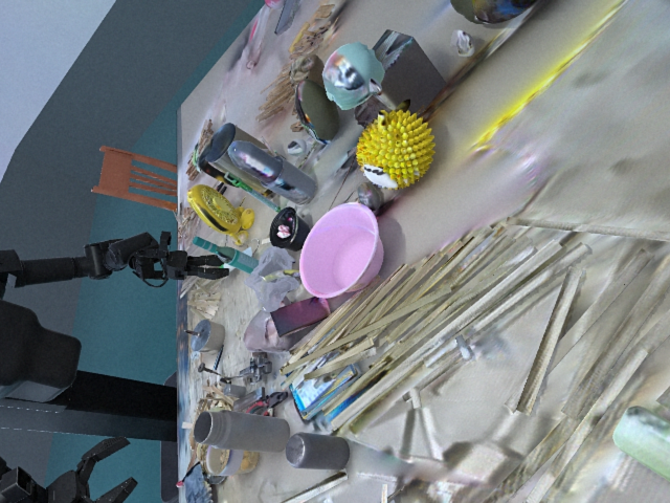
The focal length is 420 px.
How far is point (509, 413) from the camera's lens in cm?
69.0

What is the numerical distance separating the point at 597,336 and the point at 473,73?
0.708 meters

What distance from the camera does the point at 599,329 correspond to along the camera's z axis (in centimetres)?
64.9

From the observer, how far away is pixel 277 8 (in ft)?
6.772

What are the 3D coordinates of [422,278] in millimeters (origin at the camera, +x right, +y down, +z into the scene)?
(186, 57, 886)

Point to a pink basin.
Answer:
[345, 258]

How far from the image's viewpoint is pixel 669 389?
0.559m

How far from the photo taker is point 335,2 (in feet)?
5.669

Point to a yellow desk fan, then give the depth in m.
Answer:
[213,216], 1.353 m

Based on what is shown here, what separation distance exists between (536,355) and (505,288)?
0.426 feet

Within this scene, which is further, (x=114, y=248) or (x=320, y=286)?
(x=114, y=248)

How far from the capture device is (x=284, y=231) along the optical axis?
1210mm

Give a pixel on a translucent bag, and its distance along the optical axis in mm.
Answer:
(270,296), 1054 mm

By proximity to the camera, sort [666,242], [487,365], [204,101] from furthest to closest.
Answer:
[204,101], [487,365], [666,242]

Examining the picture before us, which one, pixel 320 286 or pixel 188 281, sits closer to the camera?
pixel 320 286

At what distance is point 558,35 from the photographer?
919mm

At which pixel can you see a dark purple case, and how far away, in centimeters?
(297, 310), 106.4 centimeters

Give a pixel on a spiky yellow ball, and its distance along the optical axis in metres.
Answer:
(405, 150), 0.927 metres

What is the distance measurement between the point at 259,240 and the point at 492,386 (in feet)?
2.953

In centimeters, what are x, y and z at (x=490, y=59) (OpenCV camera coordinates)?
(38.5, -47.5, 102.8)

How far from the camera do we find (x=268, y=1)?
203.0 centimetres

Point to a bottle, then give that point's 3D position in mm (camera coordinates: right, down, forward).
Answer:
[241, 157], at (-250, -250, 1135)

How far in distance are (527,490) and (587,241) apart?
416 mm
